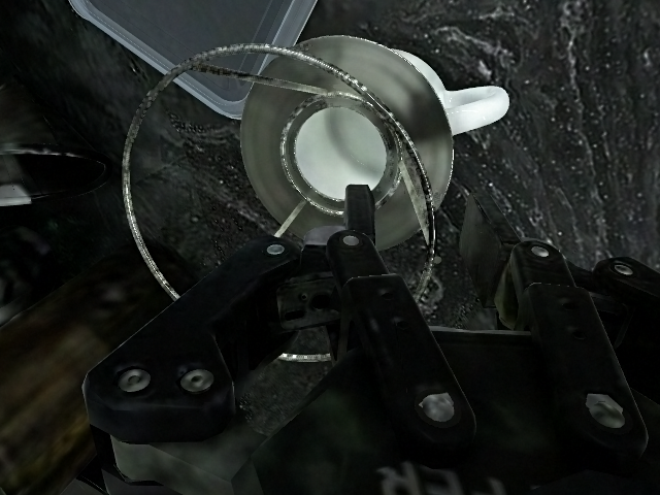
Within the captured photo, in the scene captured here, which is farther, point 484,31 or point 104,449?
point 484,31

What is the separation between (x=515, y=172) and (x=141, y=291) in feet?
0.87

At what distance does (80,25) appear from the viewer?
0.35 m

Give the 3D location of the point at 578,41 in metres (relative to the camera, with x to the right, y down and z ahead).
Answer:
(0.126, -0.104, 0.260)

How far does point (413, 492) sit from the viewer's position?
70 millimetres

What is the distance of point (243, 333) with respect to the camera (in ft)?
0.36

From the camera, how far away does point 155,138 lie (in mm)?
369

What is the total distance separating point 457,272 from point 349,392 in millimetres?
266

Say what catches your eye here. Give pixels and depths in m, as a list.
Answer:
- dark tapered container (20,147): 0.317 m
- wire stand (343,61): 0.211 m

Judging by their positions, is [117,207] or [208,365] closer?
[208,365]

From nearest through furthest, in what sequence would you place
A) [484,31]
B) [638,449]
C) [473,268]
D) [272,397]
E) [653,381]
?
[638,449] < [653,381] < [473,268] < [484,31] < [272,397]

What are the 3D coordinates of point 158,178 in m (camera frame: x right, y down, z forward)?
(-0.128, -0.051, 0.384)

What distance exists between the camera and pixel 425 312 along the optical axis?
0.36m

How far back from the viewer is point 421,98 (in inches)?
8.20

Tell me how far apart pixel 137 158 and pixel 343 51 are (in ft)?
0.75

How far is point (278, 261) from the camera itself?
118mm

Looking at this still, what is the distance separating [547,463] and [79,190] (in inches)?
16.08

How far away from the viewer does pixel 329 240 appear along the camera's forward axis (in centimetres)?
12.7
